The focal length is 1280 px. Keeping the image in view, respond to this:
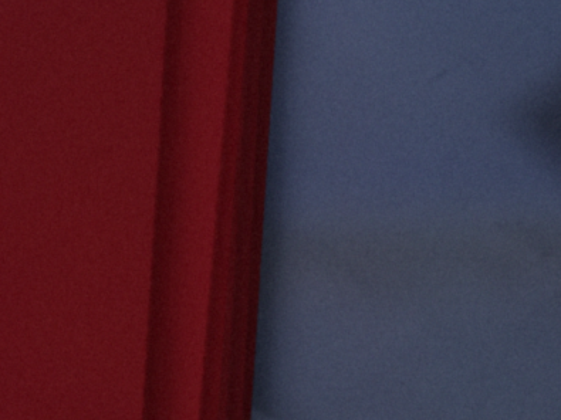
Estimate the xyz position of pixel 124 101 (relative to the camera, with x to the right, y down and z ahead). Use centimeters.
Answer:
(-2.2, -1.6, 18.3)

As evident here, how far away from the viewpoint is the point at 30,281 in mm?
163

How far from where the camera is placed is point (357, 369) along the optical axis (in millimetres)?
194

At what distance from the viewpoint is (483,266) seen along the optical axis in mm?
207

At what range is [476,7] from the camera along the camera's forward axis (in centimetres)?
24.3

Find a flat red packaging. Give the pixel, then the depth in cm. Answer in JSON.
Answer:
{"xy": [262, 148], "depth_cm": 20.9}

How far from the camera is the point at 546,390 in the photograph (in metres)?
0.194

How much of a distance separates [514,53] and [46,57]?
0.298 feet

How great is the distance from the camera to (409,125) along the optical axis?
22.5 centimetres

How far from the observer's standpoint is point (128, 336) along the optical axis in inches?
6.22

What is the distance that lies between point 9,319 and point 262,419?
0.150 ft

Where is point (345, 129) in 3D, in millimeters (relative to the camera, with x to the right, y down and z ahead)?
(11, -14, 223)

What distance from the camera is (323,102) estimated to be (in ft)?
0.744
